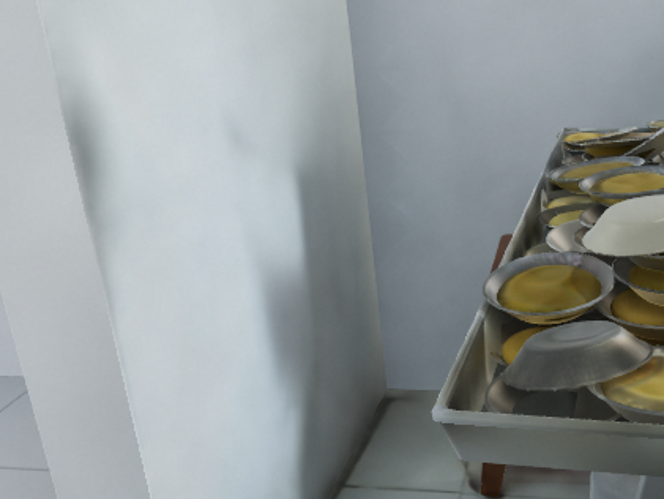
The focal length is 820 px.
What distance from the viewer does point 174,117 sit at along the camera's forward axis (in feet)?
3.868

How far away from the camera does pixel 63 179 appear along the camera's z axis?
1.000 meters

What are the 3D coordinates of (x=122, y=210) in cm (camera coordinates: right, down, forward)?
(-24.9, -4.7, 106.6)

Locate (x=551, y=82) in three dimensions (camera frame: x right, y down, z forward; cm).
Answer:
(48.1, -36.5, 174.7)

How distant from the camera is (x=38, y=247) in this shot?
1041 millimetres

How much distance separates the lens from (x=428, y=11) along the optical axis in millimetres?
1787

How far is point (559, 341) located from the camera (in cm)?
38.1

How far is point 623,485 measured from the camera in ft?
3.952

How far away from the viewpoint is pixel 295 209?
156.8 centimetres

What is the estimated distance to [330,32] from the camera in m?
1.746

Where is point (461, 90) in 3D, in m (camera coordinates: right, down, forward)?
(0.293, -0.355, 1.817)

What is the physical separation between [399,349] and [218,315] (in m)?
0.862

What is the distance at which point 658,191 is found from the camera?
1.703 feet
